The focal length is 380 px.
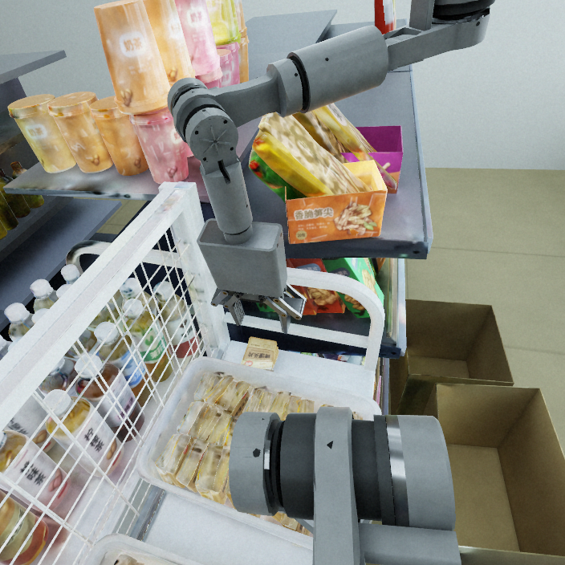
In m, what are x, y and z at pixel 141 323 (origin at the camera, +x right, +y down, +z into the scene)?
(-0.238, 0.068, 0.614)

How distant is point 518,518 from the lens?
1.431 metres

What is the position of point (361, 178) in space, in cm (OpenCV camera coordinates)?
(12.3, -16.8, 63.1)

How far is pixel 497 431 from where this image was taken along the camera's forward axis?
157.4cm

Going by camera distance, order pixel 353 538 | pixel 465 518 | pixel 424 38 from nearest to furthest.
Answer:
pixel 353 538 < pixel 424 38 < pixel 465 518

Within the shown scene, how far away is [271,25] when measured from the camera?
1730 mm

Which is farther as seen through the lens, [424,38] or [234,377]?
[234,377]

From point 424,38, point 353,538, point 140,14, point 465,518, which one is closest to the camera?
point 353,538

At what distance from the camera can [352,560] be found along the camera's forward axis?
142mm

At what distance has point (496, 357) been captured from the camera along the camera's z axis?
1610 millimetres

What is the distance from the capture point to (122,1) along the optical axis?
499 millimetres

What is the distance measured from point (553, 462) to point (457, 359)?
0.759m

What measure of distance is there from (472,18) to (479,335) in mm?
1669

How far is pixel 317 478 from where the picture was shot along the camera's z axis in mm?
158

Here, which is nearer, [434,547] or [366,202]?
[434,547]

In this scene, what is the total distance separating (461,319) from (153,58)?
1677 millimetres

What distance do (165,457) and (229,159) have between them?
423 millimetres

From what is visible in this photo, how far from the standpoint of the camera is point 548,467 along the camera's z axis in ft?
4.167

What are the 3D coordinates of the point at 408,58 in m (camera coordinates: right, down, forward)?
(0.124, -0.228, 0.401)

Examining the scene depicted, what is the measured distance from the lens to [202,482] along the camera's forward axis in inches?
19.82

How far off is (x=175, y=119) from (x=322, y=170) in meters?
0.257

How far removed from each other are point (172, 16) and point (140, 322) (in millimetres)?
483

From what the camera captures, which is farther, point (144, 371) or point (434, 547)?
point (144, 371)
